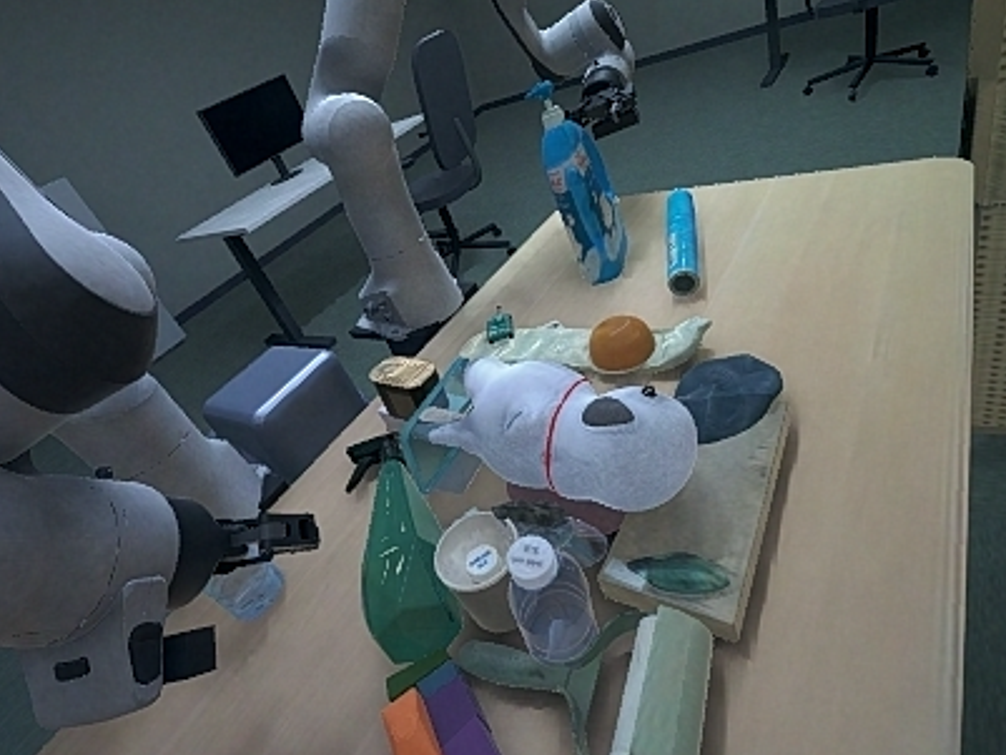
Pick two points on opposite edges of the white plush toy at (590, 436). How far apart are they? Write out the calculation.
Actual size ~ 20.2 cm
Opposite edges: (471, 409), (694, 461)
Size in the image = sqrt((694 - 471)**2 + (461 - 409)**2) = 229 px
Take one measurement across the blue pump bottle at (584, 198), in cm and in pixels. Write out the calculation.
Actual size ~ 24.9 cm
Opposite edges: (558, 125), (614, 278)
Size in the image = sqrt((614 - 558)**2 + (278 - 125)**2) = 163 px
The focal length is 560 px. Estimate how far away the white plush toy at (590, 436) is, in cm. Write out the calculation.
Distance from the camera = focal length * actual size / size in the image = 560 * 20.2 / 229 = 49.4 cm
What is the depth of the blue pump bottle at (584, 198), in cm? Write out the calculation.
Distance from the camera = focal length * actual size / size in the image = 560 * 24.9 / 163 = 85.5 cm
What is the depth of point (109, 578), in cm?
29.1
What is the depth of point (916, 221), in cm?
73.5
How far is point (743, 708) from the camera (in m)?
0.376
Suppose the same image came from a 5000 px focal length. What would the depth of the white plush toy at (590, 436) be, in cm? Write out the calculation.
Distance from the camera = focal length * actual size / size in the image = 5000 * 20.2 / 229 = 441.0 cm
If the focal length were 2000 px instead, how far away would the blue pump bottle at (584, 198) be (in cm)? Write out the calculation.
Distance from the camera = focal length * actual size / size in the image = 2000 * 24.9 / 163 = 305.5 cm
